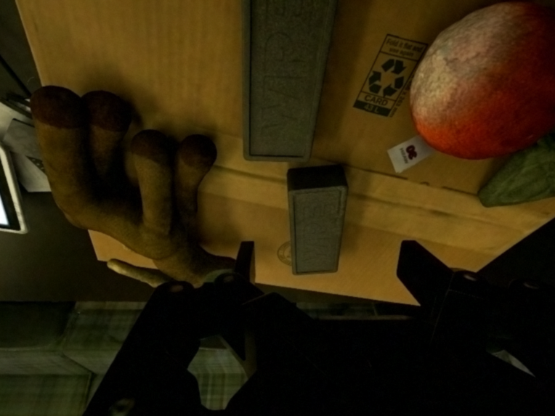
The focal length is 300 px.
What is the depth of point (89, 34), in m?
0.189
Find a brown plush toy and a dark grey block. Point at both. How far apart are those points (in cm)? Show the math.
Brown plush toy: pixel (86, 139), depth ≈ 21.4 cm
Dark grey block: pixel (293, 67), depth ≈ 17.8 cm
Gap in the image plane ≈ 14.8 cm
Depth gap = 21.4 - 17.8 = 3.6 cm
Distance = sqrt(gap in the image plane^2 + depth gap^2) = sqrt(14.8^2 + 3.6^2) = 15.2 cm
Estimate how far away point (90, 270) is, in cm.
86.5
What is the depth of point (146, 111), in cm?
22.7
